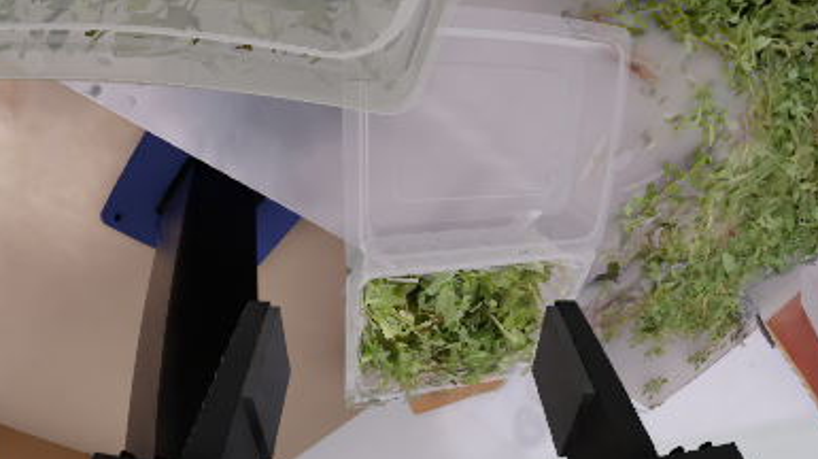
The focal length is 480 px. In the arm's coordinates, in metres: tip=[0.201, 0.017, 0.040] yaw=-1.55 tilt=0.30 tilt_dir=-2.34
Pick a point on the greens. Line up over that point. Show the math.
Greens: pixel (442, 315)
Spot straight below the gripper: (366, 192)
Gap right in the image: about 0.036 m
Gap up in the image: about -0.071 m
Image right, in the arm's axes = (cos(yaw), sin(yaw)) = (cos(-1.55), sin(-1.55)) = (0.021, -1.000)
Image up, in the arm's axes = (-sin(yaw), cos(yaw)) = (1.000, 0.021)
Move = gap right * image right + gap up * image up = 0.036 * (0.021, -1.000) + (-0.071) * (1.000, 0.021) = (-0.070, -0.037) m
Goal = tip + move = (0.201, 0.017) + (-0.070, -0.037) = (0.131, -0.020) m
Distance to move = sqrt((-0.070)^2 + (-0.037)^2) = 0.079 m
Lined up already (within 0.02 m)? 0.079 >= 0.02, so no
